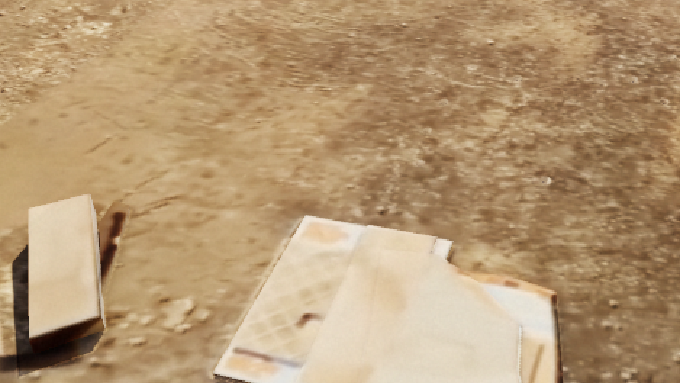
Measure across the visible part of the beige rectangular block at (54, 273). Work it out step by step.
Real size ≈ 9.6 cm
Opposite edges: (29, 276), (101, 270)
Size in pixels = √((101 - 29)² + (276 - 270)²) = 72 px
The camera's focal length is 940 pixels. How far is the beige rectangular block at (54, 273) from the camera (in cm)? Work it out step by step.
Depth = focal length × real size / size in pixels = 940 × 9.6 / 72 = 125.3 cm
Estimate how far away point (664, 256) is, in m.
1.299
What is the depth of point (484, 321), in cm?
121.6
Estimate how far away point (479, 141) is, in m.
1.498
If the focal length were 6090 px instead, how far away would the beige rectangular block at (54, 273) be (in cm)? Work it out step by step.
Depth = focal length × real size / size in pixels = 6090 × 9.6 / 72 = 812.0 cm
